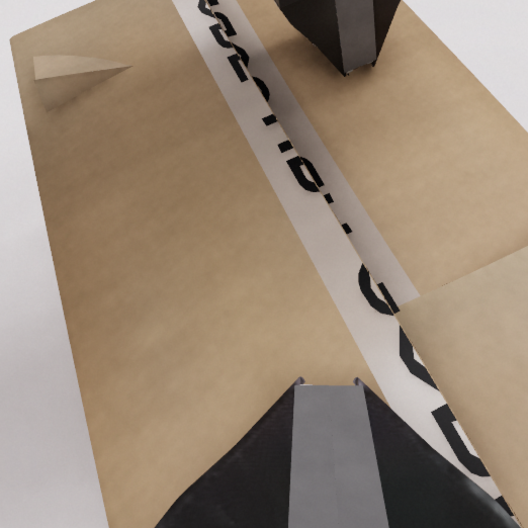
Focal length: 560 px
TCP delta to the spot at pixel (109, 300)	Left 52 millimeters, up 14 millimeters, forward 39 millimeters.
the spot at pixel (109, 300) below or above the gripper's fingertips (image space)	Above.
